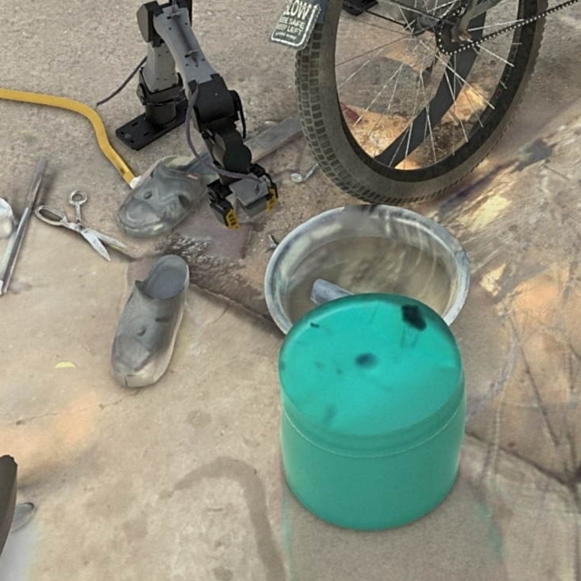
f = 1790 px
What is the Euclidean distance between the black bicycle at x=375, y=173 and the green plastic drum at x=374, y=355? 55 cm
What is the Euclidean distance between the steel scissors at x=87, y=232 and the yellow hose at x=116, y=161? 20 cm
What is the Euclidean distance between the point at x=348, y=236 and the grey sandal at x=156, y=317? 43 cm
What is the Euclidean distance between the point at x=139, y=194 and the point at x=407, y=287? 58 cm
